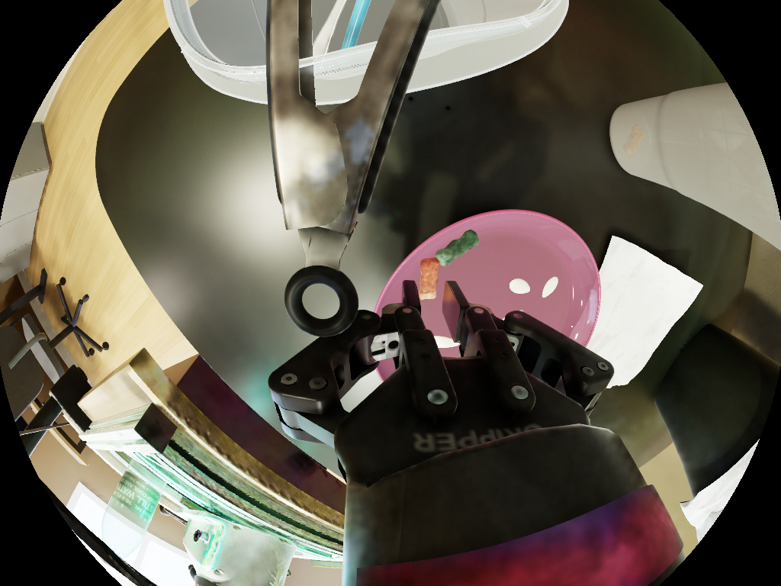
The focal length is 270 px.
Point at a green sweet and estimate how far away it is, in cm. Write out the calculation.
Pixel: (465, 245)
Endpoints: (438, 260), (477, 234)
Apparent span = sqrt((477 - 438)^2 + (260 - 234)^2) = 47 px
Real span: about 3.0 cm
Distance = focal length * real span / apparent span = 270 * 3.0 / 47 = 17.2 cm
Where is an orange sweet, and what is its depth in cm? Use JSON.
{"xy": [426, 288], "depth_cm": 17.8}
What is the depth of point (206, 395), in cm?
24.7
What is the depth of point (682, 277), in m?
0.164
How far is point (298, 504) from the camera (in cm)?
27.8
